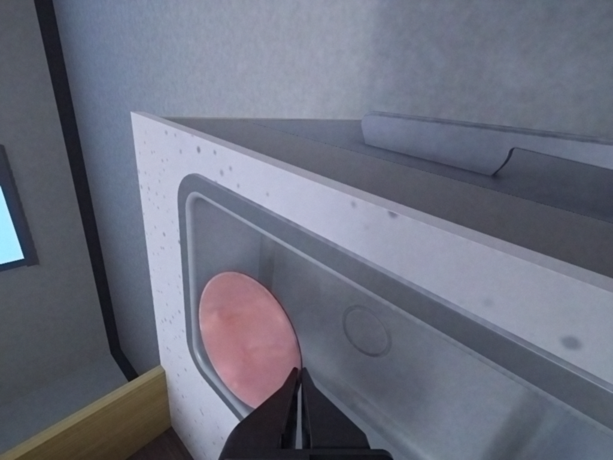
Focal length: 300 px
### I want the one farther from the camera, pixel <399, 23> or pixel <140, 162>.
Pixel <399, 23>

### What's farther from the viewpoint: pixel <445, 251> or the pink plate at pixel <241, 350>?
The pink plate at pixel <241, 350>

### Calculate the distance from the pink plate at pixel <241, 350> to pixel <563, 361>. Use centimeters.
18.9 centimetres

